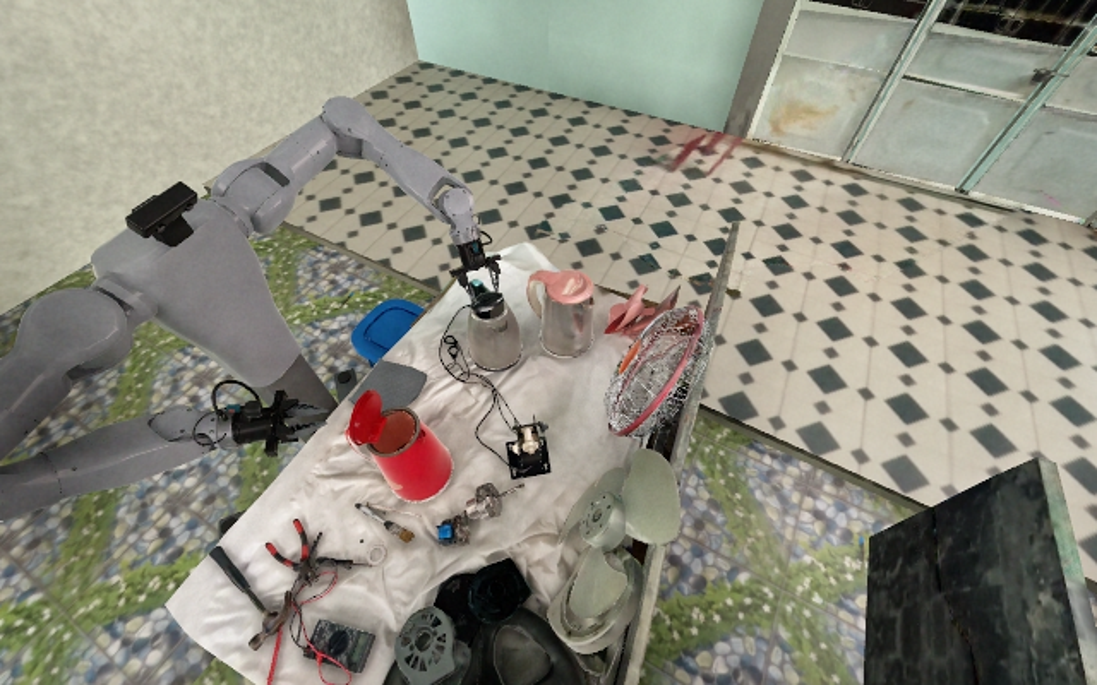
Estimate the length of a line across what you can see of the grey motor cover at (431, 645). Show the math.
Actual size: about 13.2 cm
Endpoints: (394, 650), (455, 642)
Size in pixels = sqrt((455 - 394)^2 + (650 - 642)^2) = 62 px
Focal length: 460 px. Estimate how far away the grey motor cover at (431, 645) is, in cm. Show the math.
Distance from the camera = focal length * actual size / size in pixels = 460 * 13.2 / 62 = 97.9 cm
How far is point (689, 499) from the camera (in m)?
1.811
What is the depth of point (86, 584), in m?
1.633
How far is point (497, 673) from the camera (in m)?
0.912
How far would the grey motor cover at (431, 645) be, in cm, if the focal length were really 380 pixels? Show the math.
Distance from the camera = focal length * actual size / size in pixels = 380 * 13.2 / 62 = 80.9 cm
